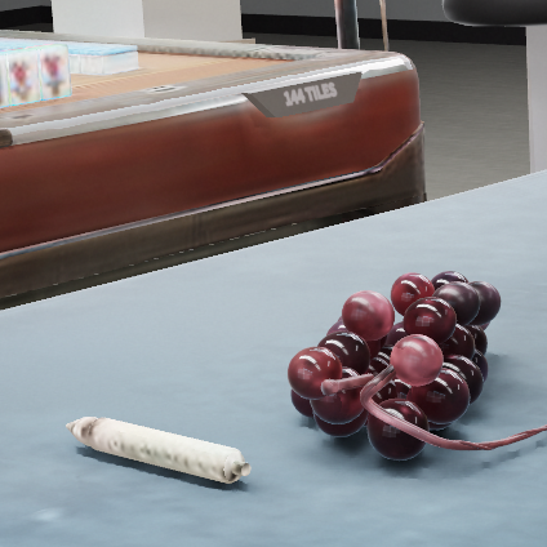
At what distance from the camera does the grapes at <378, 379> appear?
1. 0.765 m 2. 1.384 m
1.
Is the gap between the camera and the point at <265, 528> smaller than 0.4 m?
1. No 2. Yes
1.
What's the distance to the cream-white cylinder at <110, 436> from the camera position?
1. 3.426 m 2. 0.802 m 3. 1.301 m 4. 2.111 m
2.
